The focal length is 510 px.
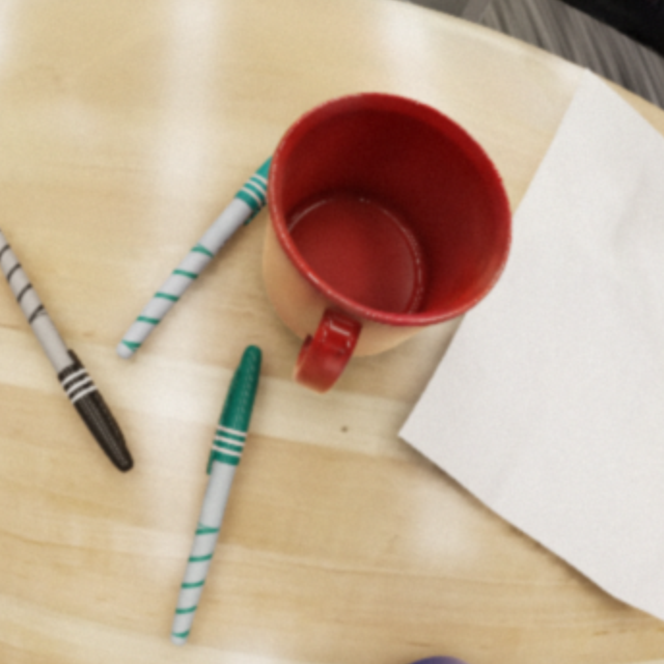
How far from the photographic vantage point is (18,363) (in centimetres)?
20.5

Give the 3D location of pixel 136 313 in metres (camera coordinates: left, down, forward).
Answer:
(0.089, -0.009, 0.220)

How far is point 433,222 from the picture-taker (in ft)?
0.738

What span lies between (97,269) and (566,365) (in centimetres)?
24.1

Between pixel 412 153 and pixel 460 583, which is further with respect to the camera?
pixel 460 583

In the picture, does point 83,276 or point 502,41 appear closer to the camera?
point 83,276

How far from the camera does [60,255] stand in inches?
8.59

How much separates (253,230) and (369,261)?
0.056m

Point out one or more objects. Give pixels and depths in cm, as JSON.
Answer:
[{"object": "red mug", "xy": [408, 221], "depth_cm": 24.3}, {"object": "marker", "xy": [219, 470], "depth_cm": 20.5}, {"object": "white paper", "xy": [591, 458], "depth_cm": 24.1}]

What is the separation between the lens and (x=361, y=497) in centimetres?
22.2

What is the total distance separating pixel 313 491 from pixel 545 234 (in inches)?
7.25

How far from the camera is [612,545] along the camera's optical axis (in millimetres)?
230

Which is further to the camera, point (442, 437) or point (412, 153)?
point (442, 437)

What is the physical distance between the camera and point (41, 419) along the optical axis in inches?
7.98

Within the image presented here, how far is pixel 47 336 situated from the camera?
0.658ft

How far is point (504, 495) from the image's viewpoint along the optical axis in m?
0.229

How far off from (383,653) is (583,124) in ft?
1.082

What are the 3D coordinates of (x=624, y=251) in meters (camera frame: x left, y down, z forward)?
(-0.178, -0.052, 0.273)
